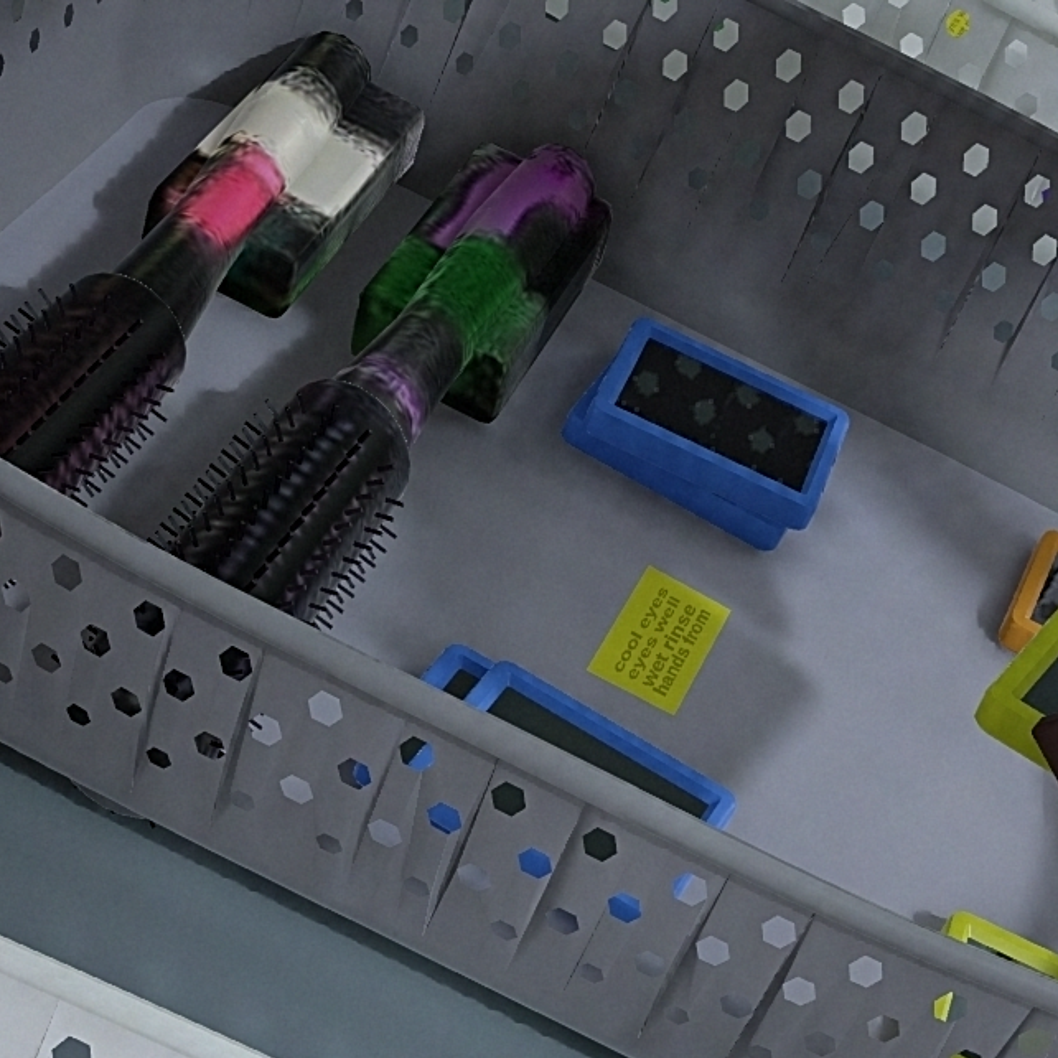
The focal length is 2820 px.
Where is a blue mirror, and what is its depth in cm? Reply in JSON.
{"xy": [724, 432], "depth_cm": 60.5}
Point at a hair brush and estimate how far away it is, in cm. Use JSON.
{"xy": [279, 220], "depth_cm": 59.4}
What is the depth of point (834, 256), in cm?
64.7
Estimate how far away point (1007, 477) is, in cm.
65.4
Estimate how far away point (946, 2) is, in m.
0.673
